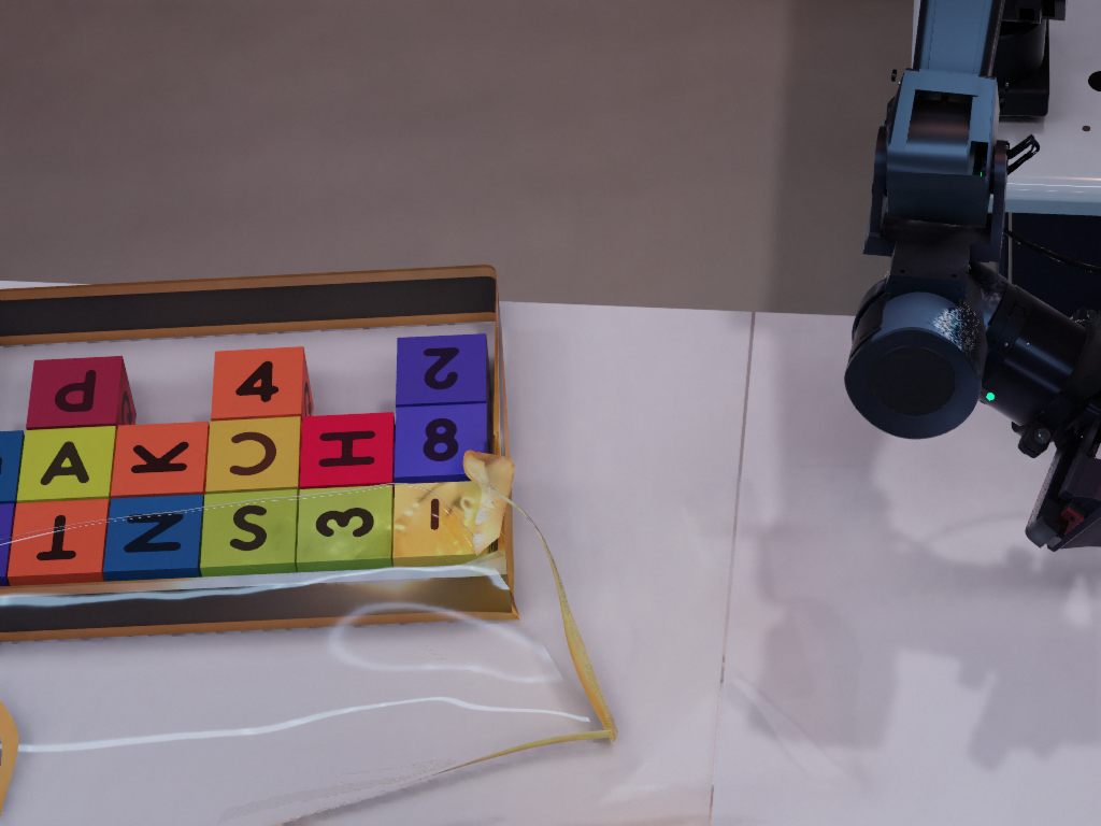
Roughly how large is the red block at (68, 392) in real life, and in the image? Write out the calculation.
Actual size ≈ 5.7 cm
Edge pixels: (30, 393), (130, 392)
Size in the image = √((130 − 30)² + (393 − 392)²) = 100 px
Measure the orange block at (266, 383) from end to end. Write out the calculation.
Actual size ≈ 5.5 cm
Edge pixels: (212, 383), (309, 383)
Size in the image = 309 − 212 = 97 px
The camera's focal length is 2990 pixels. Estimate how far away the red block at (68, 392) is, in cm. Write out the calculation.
Distance from the camera = focal length × actual size / size in the image = 2990 × 5.7 / 100 = 170.4 cm
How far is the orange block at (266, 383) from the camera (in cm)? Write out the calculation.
Distance from the camera = focal length × actual size / size in the image = 2990 × 5.5 / 97 = 169.5 cm
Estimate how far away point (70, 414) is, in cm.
162.2
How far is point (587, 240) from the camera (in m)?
2.797
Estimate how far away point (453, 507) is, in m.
1.566
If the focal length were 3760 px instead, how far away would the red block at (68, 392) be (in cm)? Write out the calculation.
Distance from the camera = focal length × actual size / size in the image = 3760 × 5.7 / 100 = 214.3 cm
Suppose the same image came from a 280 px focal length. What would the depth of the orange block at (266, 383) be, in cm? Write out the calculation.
Distance from the camera = focal length × actual size / size in the image = 280 × 5.5 / 97 = 15.9 cm
